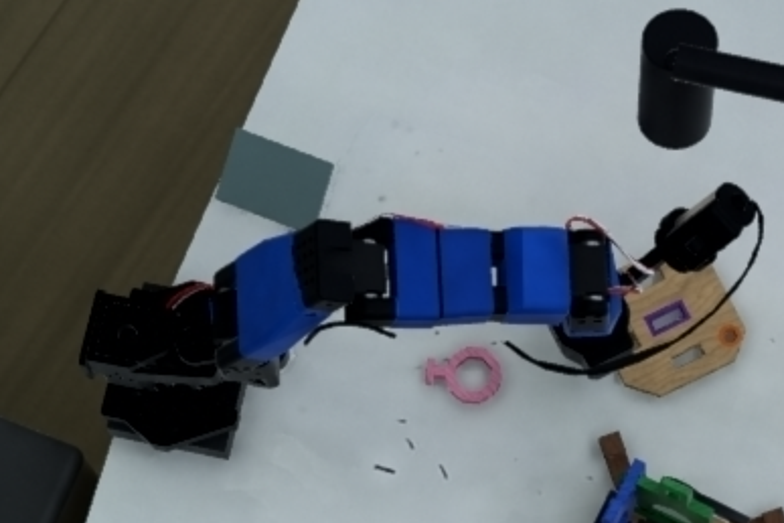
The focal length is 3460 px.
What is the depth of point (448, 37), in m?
2.29
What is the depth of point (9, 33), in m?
3.09
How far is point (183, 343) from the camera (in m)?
2.15
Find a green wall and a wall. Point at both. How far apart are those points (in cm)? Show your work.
Green wall: at (653, 493), depth: about 212.9 cm
Wall: at (622, 503), depth: about 212.5 cm
Difference across the image: about 2.0 cm
Depth difference = 212.9 - 212.5 = 0.4 cm
Straight-line distance = sqrt(difference across the image^2 + depth difference^2) = sqrt(2.0^2 + 0.4^2) = 2.0 cm
